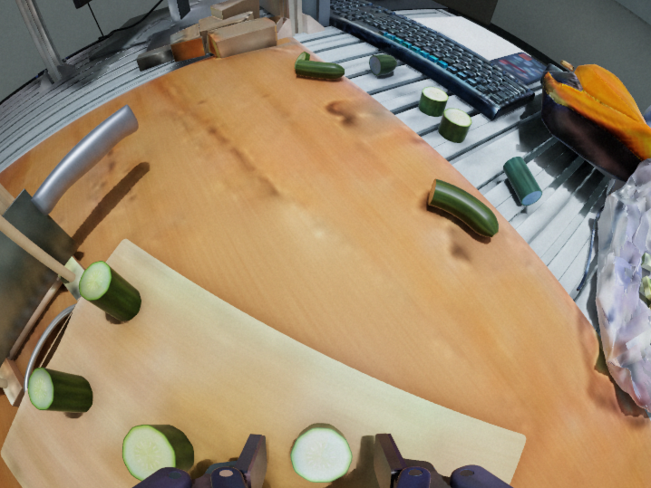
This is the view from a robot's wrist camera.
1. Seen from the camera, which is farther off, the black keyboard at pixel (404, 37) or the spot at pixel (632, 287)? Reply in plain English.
Comparing the spot at pixel (632, 287) and the black keyboard at pixel (404, 37), the more distant object is the black keyboard at pixel (404, 37).
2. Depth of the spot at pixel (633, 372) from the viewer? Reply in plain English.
The distance from the camera to the spot at pixel (633, 372) is 157 mm.
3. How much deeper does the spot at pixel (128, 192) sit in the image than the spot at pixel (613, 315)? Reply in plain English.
The depth of the spot at pixel (128, 192) exceeds that of the spot at pixel (613, 315) by 78 mm.
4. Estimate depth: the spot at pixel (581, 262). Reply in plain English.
The spot at pixel (581, 262) is at a depth of 238 mm.
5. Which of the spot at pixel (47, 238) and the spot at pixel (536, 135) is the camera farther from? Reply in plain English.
Measured from the camera, the farther of the spot at pixel (47, 238) and the spot at pixel (536, 135) is the spot at pixel (536, 135).
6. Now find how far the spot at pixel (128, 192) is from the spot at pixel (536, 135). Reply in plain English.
In the real scene, the spot at pixel (536, 135) and the spot at pixel (128, 192) are separated by 482 mm, point to point.
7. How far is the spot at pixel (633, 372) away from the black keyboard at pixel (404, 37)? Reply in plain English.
distance from the spot at pixel (633, 372) to the black keyboard at pixel (404, 37) is roughly 511 mm
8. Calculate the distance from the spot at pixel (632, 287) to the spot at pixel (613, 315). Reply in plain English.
The vector from the spot at pixel (632, 287) to the spot at pixel (613, 315) has a length of 30 mm.
